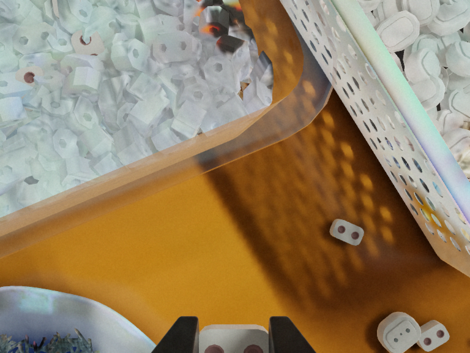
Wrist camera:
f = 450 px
Do you need to move left to be aligned with the white perforated basket at x=454, y=180?
Answer: No
In the tool frame, what's the up-or-down component of the offset to the white perforated basket at x=454, y=180 from the tool axis?
Answer: Up by 10 mm
How far does the hand need to go straight ahead to be even with the clear plastic box at x=272, y=27?
Answer: Approximately 76 mm
